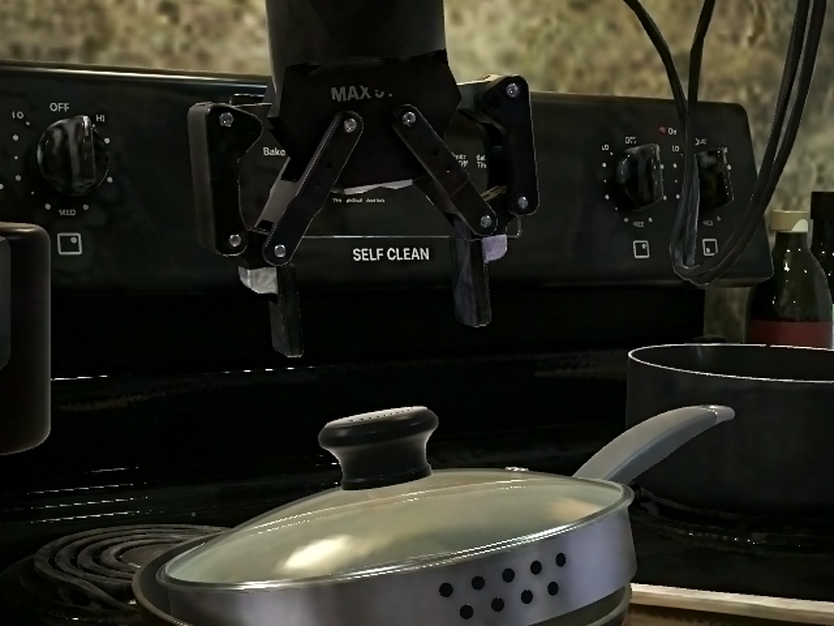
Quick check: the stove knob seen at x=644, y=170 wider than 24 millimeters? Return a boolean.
True
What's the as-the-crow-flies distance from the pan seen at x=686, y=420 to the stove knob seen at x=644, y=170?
423 millimeters or so.
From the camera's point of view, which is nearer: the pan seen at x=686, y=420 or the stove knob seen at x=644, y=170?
The pan is closer.
